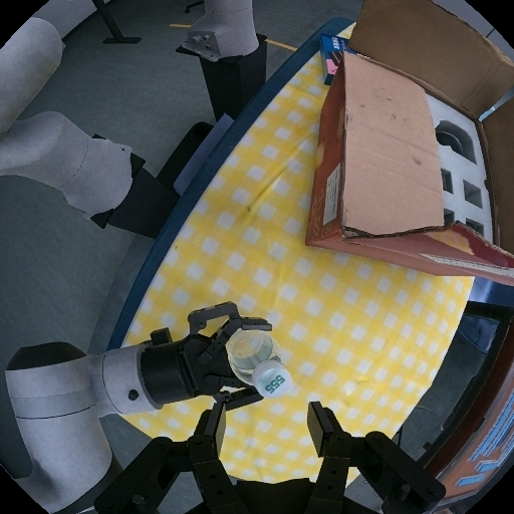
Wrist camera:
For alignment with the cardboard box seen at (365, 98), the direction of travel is right.
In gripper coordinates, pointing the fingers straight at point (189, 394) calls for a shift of 8.3 centimetres to the left and 4.2 centimetres down.
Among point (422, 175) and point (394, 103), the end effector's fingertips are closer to point (422, 175).
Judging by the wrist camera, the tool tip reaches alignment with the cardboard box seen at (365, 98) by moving up.
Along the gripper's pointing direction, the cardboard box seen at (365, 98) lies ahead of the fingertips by 9.9 centimetres.
